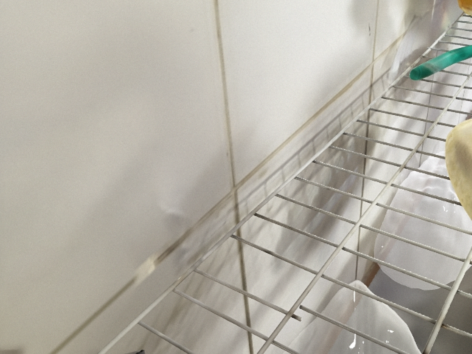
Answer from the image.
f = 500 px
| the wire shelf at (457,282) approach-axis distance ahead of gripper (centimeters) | 11.7 |
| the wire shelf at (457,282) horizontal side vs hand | right |
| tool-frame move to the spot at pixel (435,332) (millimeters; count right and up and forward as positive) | [123, -11, 86] |
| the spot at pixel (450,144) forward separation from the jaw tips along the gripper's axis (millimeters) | 203 |
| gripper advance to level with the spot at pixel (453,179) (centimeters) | 19.0 |
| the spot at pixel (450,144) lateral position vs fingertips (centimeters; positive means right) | 18.7 |
